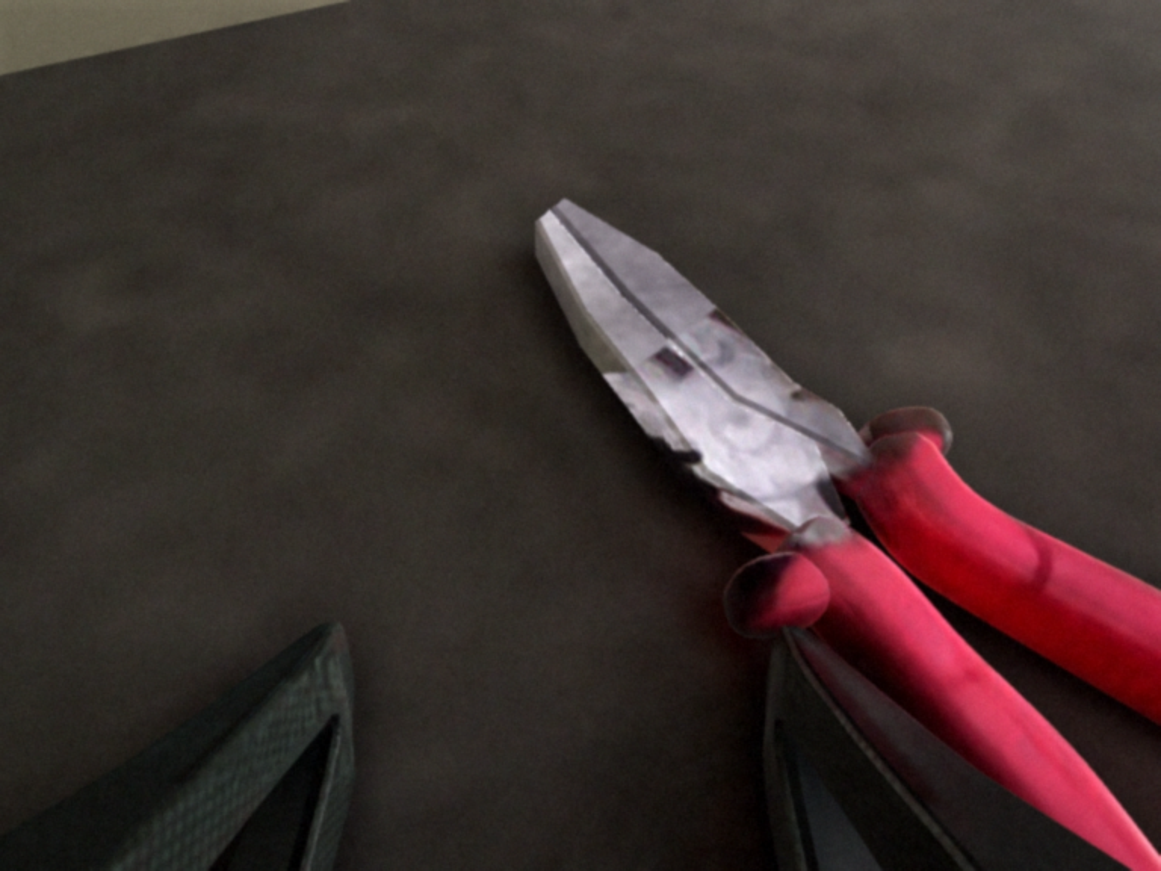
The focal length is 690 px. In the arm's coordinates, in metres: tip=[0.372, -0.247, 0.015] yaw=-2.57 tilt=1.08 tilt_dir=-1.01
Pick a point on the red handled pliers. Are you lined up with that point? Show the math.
Red handled pliers: at (724, 455)
Spot straight below the gripper: (556, 677)
Gap right in the picture ≈ 0.026 m
Gap up in the picture ≈ 0.030 m
Picture right, in the arm's axes = (cos(yaw), sin(yaw)) = (cos(-2.57), sin(-2.57)) = (-0.841, -0.541)
Picture up, in the arm's axes = (-sin(yaw), cos(yaw)) = (0.541, -0.841)
Move = gap right × picture right + gap up × picture up = 0.026 × (-0.841, -0.541) + 0.030 × (0.541, -0.841) = (-0.006, -0.039) m
New position = tip + move = (0.372, -0.247) + (-0.006, -0.039) = (0.366, -0.286) m
Distance to move = √((-0.006)² + (-0.039)²) = 0.039 m
Lined up (within 0.02 m)? 0.039 ≥ 0.02, so no
